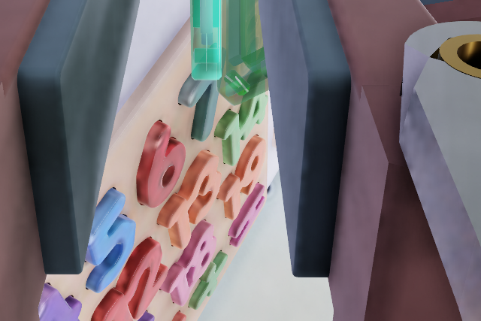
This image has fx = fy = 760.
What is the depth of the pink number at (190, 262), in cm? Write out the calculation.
Real size ≈ 4.2 cm
Edges: (171, 296), (213, 226)
Size in pixels = √((213 − 171)² + (296 − 226)²) = 82 px
Depth = focal length × real size / size in pixels = 760 × 4.2 / 82 = 38.9 cm
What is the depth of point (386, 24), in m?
0.059
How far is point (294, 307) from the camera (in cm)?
48.6
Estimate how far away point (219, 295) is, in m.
0.496
